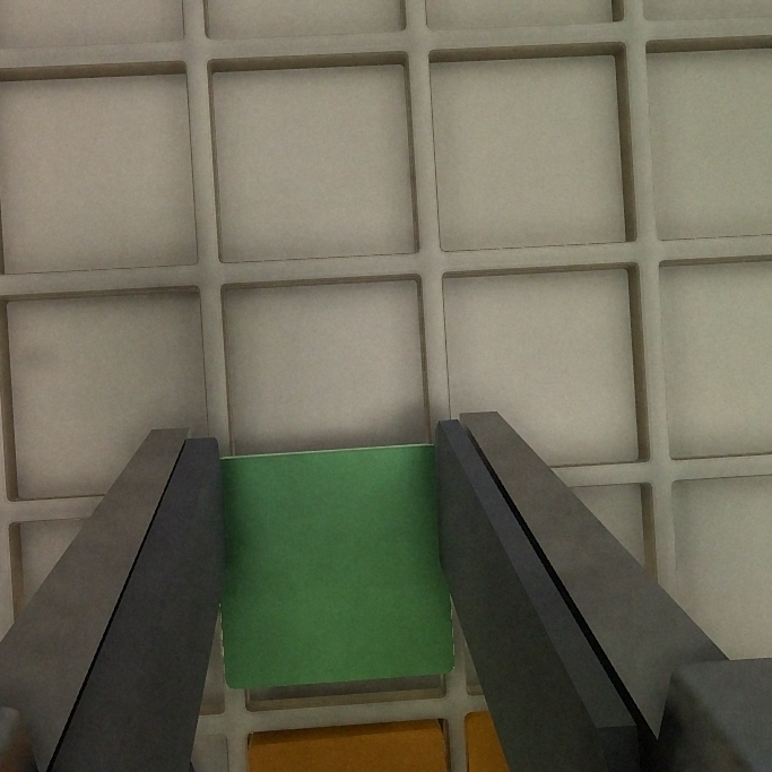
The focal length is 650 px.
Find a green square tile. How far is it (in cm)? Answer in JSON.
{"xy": [339, 587], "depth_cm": 7.2}
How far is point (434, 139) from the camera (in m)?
0.090
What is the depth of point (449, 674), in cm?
8.7
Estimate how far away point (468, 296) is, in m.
0.090
